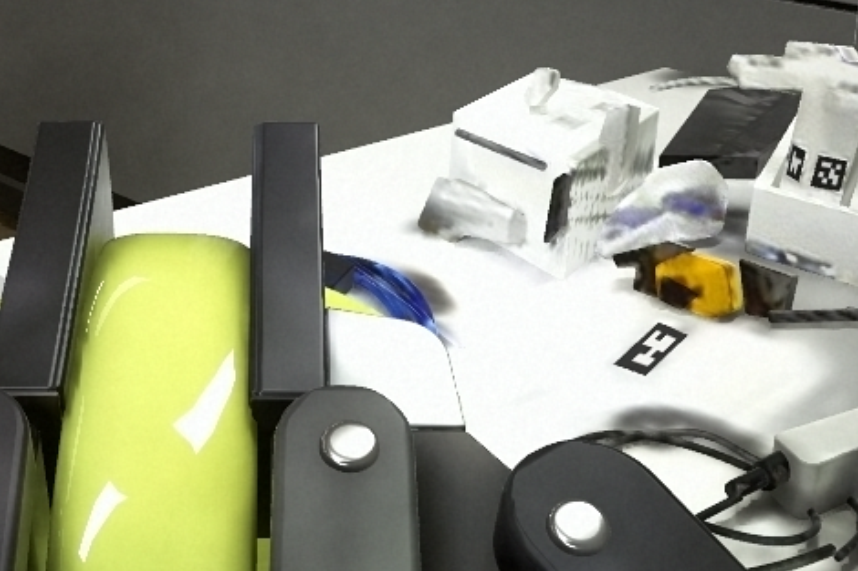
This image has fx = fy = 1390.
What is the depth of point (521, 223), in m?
0.846
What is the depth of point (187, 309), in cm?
12.9
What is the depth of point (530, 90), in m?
0.902
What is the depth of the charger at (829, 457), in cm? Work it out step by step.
True span: about 3.3 cm
Endpoints: (815, 421), (846, 497)
Apparent span = sqrt((846 - 815)^2 + (497 - 421)^2) = 82 px
Depth = focal length * true span / apparent span = 1390 * 3.3 / 82 = 55.9 cm
